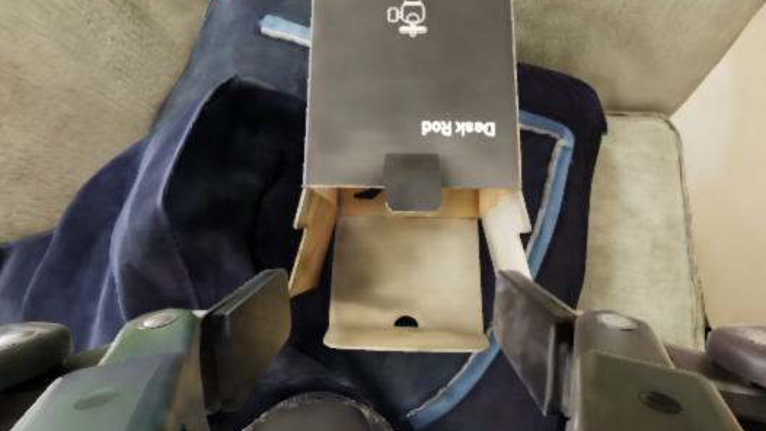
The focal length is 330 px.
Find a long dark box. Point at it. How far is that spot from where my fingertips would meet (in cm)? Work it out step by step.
Where the fingertips would meet: pixel (389, 296), depth ≈ 10.8 cm
Long dark box: pixel (425, 40), depth ≈ 13.9 cm
Ahead = object depth - fingertip depth = 13.9 - 10.8 = 3.1 cm
Right of the fingertips ≈ 1.5 cm
Down from the fingertips ≈ -10.1 cm
Total distance = sqrt(ahead^2 + right^2 + down^2) = sqrt(3.1^2 + 1.5^2 + (-10.1)^2) = 10.7 cm
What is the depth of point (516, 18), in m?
0.339
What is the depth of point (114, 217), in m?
0.163
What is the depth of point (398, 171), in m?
0.123
